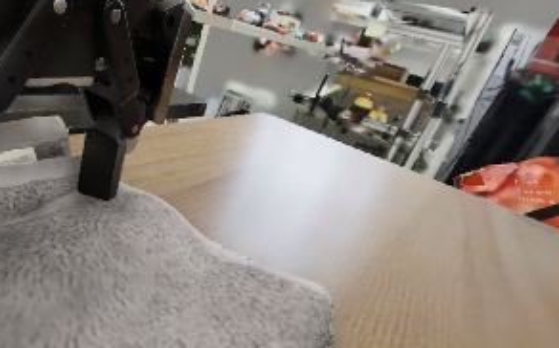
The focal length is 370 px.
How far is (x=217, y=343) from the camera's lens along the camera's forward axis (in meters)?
0.129

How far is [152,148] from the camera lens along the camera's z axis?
30.7 cm

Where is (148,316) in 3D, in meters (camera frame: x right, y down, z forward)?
(-0.050, 0.053, 0.128)

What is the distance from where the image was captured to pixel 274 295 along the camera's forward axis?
15.3cm

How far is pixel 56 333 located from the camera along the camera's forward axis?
0.101m

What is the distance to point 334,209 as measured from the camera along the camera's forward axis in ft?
1.080

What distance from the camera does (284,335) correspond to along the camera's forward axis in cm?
13.8

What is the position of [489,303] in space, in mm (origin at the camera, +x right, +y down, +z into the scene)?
(117, 81, 277)

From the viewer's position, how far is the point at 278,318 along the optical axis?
14.4 cm

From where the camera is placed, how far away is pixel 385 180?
471mm

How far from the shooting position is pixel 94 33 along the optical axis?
0.406ft
